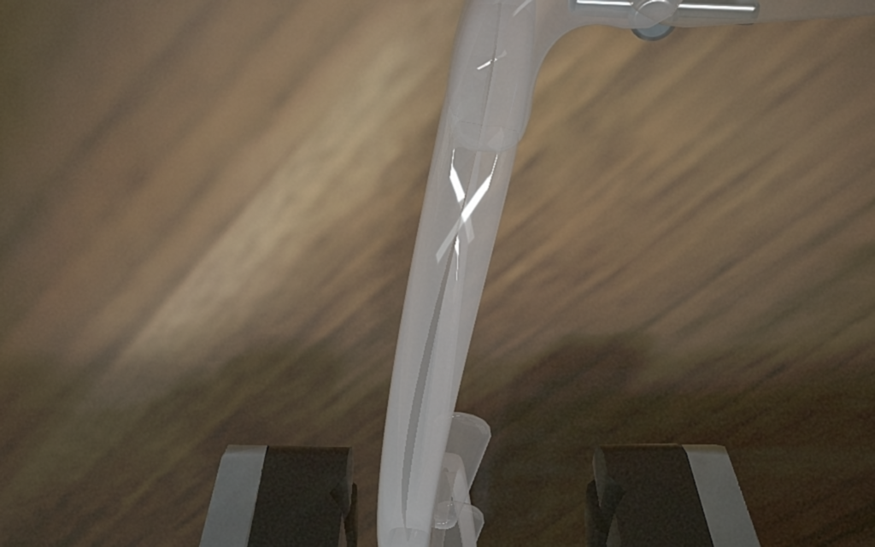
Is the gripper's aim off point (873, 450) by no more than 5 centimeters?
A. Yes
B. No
B.

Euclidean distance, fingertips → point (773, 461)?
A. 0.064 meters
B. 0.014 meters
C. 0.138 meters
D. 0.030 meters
A.

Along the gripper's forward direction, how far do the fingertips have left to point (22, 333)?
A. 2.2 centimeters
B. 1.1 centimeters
A.

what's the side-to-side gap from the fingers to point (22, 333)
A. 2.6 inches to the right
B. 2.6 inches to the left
B.

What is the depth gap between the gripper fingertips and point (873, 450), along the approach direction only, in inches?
0.9 inches

